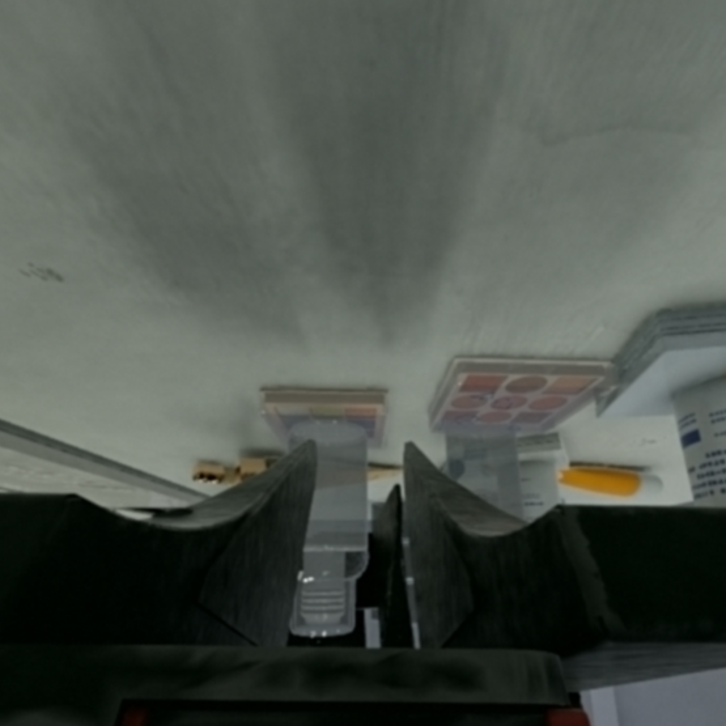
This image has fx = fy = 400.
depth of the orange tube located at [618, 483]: 13.4 inches
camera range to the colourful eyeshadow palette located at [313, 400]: 8.1 inches
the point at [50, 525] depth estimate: 1.2 inches
